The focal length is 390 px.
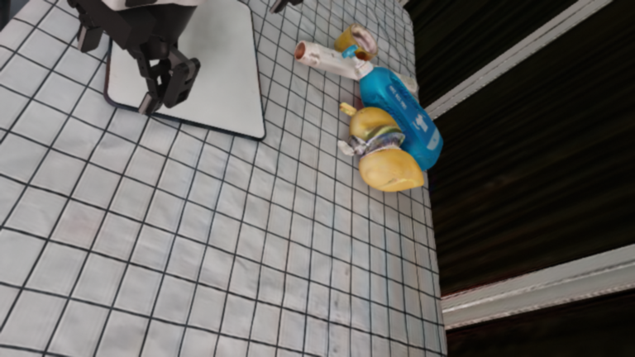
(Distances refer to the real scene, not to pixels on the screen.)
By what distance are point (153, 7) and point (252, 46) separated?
36.1cm

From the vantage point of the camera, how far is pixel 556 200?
27.75 inches

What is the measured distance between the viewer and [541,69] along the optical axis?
0.84 metres

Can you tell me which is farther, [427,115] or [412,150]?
[427,115]

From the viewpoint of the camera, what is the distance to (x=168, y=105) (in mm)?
415

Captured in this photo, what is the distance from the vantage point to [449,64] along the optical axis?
3.546ft

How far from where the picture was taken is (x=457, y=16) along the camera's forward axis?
112.9 centimetres

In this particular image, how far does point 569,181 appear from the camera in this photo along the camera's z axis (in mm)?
700

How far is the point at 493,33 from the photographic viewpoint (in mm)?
987

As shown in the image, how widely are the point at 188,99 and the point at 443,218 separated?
622 millimetres

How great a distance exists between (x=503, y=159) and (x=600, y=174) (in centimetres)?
19.4

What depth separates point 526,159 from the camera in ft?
2.58

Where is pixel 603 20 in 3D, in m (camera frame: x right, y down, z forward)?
(0.555, -0.307, 0.766)

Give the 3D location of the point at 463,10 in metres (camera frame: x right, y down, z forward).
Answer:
(0.414, -0.477, 1.119)

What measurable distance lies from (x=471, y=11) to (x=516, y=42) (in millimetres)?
228

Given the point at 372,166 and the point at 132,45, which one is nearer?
the point at 132,45

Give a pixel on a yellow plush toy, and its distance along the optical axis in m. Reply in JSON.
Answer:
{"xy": [379, 157], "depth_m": 0.679}

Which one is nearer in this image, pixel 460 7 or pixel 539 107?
pixel 539 107
